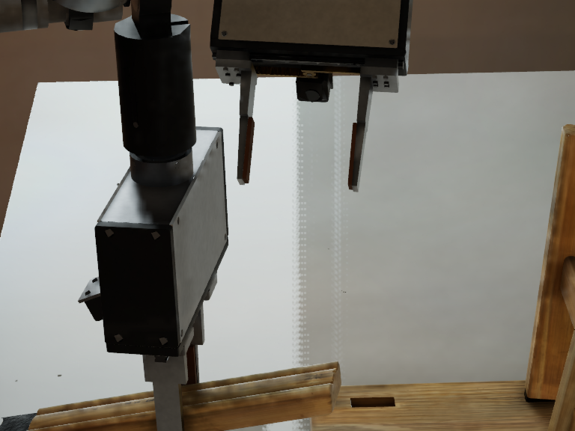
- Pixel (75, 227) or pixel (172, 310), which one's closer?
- pixel (172, 310)
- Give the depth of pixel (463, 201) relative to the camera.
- 5 feet
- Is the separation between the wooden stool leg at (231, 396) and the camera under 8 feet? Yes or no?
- yes
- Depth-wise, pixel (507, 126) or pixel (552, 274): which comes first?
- pixel (552, 274)
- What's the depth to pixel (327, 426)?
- 4 feet
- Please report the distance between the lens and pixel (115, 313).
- 3 feet
